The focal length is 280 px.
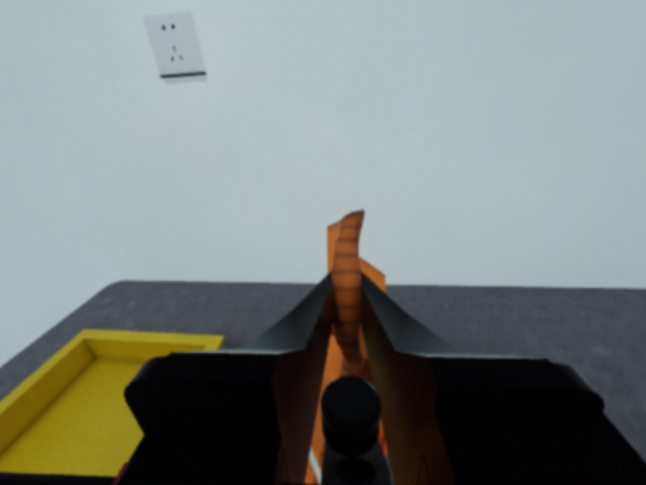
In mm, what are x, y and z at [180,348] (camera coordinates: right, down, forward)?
(-251, 190, 492)

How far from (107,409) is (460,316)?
650 millimetres

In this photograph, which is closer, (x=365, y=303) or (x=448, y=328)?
(x=365, y=303)

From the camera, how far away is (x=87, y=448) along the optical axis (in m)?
0.396

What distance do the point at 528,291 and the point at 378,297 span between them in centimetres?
69.2

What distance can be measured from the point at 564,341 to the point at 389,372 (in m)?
0.611

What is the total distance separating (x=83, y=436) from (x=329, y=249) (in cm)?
50.1

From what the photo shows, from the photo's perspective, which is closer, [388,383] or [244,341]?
[388,383]

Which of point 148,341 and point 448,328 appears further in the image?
point 448,328

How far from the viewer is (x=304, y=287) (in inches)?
27.30

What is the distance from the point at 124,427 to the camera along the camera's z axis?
41.8cm

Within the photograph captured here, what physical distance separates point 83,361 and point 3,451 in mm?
138

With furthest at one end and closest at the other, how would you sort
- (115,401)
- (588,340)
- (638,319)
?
(638,319) > (588,340) > (115,401)

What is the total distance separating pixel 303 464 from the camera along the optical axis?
80mm

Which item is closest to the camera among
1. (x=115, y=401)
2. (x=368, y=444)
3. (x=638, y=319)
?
(x=368, y=444)

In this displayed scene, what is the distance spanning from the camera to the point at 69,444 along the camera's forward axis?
0.402m

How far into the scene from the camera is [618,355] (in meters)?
0.465

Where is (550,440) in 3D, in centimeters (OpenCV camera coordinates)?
(3.6, 3.2, 4.3)

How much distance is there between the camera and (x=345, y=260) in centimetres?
11.8

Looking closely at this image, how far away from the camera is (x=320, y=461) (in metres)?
0.150

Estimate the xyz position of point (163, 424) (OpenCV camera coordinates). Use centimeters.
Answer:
(-3.2, 3.7, 5.6)

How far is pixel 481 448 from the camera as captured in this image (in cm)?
4.3

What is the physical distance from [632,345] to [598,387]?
0.139 meters
